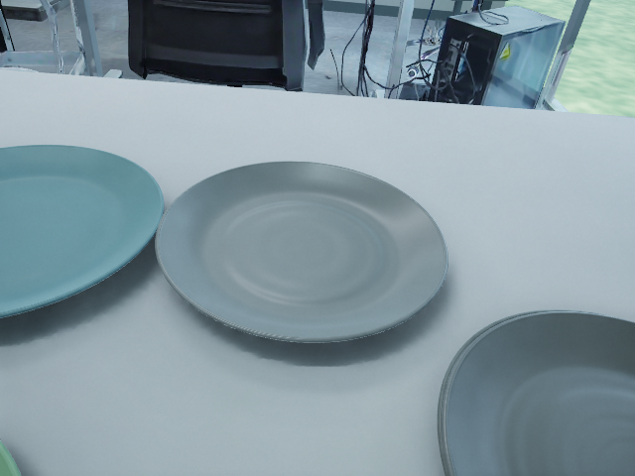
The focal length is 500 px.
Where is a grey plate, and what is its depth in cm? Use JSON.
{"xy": [355, 248], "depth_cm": 32.8}
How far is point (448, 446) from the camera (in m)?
0.200
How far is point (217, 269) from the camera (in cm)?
30.0
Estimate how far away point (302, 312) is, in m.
0.277
